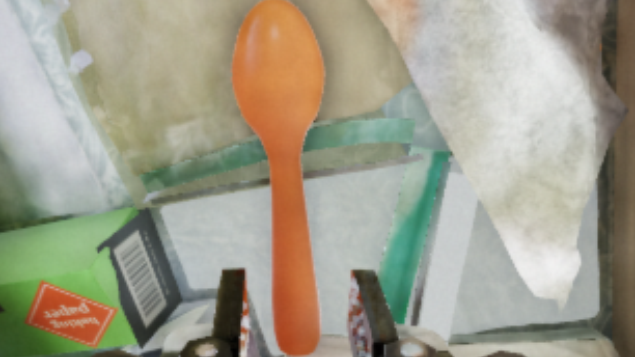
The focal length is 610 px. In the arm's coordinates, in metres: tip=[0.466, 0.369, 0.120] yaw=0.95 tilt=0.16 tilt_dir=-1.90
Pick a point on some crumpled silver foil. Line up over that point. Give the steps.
Crumpled silver foil: pixel (546, 125)
Where the gripper would land: (317, 191)
Error right in the picture ≈ 0.076 m
Error up in the picture ≈ 0.038 m
Picture right, in the arm's axes = (cos(yaw), sin(yaw)) = (cos(0.95), sin(0.95)) = (0.582, 0.813)
Picture up, in the arm's axes = (-sin(yaw), cos(yaw)) = (-0.813, 0.582)
Move = error right × picture right + error up × picture up = 0.076 × (0.582, 0.813) + 0.038 × (-0.813, 0.582) = (0.013, 0.084) m
Target = tip + move = (0.466, 0.369) + (0.013, 0.084) = (0.479, 0.453) m
Distance to move = √(0.013² + 0.084²) = 0.085 m
Lined up to begin with (within 0.02 m)? 0.085 ≥ 0.02, so no
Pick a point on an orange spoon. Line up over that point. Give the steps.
Orange spoon: pixel (285, 48)
Where the gripper would land: (317, 191)
Error right in the picture ≈ -0.013 m
Error up in the picture ≈ 0.060 m
Picture right, in the arm's axes = (cos(yaw), sin(yaw)) = (cos(0.95), sin(0.95)) = (0.582, 0.813)
Picture up, in the arm's axes = (-sin(yaw), cos(yaw)) = (-0.813, 0.582)
Move = error right × picture right + error up × picture up = -0.013 × (0.582, 0.813) + 0.060 × (-0.813, 0.582) = (-0.056, 0.024) m
Target = tip + move = (0.466, 0.369) + (-0.056, 0.024) = (0.410, 0.393) m
Distance to move = √((-0.056)² + 0.024²) = 0.061 m
Lined up to begin with (within 0.02 m)? 0.061 ≥ 0.02, so no
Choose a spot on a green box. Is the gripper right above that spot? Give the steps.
Green box: pixel (40, 293)
Where the gripper would land: (317, 191)
Error right in the picture ≈ -0.099 m
Error up in the picture ≈ -0.025 m
Picture right, in the arm's axes = (cos(yaw), sin(yaw)) = (cos(0.95), sin(0.95)) = (0.582, 0.813)
Picture up, in the arm's axes = (-sin(yaw), cos(yaw)) = (-0.813, 0.582)
Move = error right × picture right + error up × picture up = -0.099 × (0.582, 0.813) + (-0.025) × (-0.813, 0.582) = (-0.037, -0.095) m
Target = tip + move = (0.466, 0.369) + (-0.037, -0.095) = (0.429, 0.274) m
Distance to move = √((-0.037)² + (-0.095)²) = 0.102 m
Lined up (within 0.02 m)? 0.102 ≥ 0.02, so no
